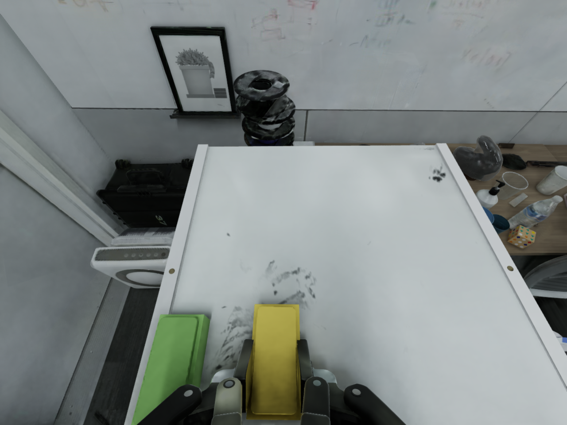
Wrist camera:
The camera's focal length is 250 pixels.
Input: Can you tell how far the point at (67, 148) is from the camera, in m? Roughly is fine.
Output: That's 1.14 metres.
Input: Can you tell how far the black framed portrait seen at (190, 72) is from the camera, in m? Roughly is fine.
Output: That's 1.01 metres.
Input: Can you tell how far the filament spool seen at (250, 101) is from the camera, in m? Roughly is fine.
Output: That's 0.92 metres.
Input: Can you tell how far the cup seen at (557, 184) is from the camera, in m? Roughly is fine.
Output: That's 1.07 metres.
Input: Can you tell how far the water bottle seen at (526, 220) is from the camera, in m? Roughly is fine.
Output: That's 0.97 metres.
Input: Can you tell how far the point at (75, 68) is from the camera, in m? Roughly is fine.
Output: That's 1.02 metres.
